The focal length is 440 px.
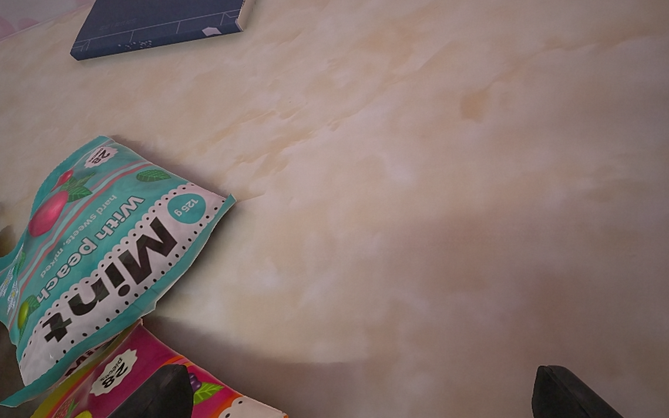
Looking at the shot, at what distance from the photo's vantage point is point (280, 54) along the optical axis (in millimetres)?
304

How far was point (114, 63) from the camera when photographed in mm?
378

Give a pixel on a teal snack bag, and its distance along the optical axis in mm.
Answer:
(79,269), 223 mm

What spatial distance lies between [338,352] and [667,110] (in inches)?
7.08

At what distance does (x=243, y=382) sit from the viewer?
0.21 m

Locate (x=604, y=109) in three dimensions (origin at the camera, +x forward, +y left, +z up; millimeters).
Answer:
(203, -125, 46)

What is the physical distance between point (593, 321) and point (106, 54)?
0.41 metres

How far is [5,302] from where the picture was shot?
0.25 meters

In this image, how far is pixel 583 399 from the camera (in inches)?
3.16

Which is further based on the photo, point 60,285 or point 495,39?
point 495,39

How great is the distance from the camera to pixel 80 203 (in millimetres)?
245

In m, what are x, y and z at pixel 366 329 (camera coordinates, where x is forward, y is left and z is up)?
(0.197, -0.014, -0.054)

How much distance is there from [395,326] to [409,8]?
7.88 inches

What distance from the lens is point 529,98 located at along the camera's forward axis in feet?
0.72

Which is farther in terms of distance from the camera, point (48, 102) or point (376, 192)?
point (48, 102)

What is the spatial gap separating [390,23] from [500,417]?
0.23 metres

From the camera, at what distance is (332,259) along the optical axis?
218 millimetres

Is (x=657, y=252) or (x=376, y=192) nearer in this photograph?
(x=657, y=252)
